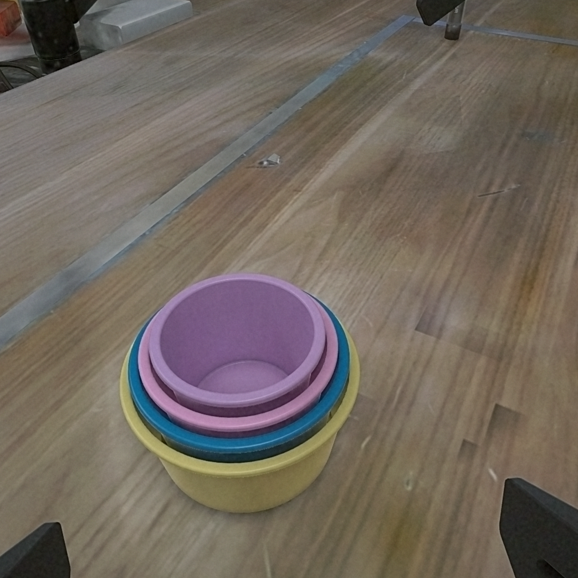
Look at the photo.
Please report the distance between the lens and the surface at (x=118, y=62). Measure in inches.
22.4 inches

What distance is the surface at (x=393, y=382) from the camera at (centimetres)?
25.2 centimetres

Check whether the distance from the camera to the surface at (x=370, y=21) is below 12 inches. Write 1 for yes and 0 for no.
0

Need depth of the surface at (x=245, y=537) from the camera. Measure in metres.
0.200 metres

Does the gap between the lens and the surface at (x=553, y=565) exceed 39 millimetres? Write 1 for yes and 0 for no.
1

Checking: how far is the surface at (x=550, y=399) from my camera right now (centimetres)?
24.4 centimetres

